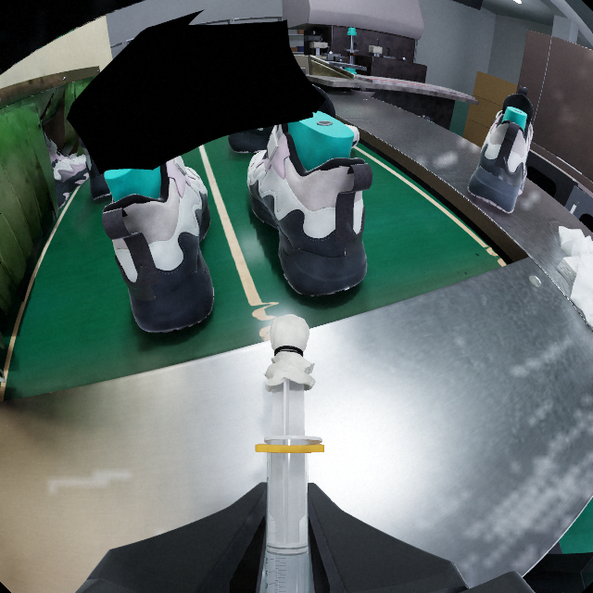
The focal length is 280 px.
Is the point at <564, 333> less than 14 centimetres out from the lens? No.
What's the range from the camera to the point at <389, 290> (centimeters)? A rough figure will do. 27 centimetres.
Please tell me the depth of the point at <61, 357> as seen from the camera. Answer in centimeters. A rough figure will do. 21 centimetres.
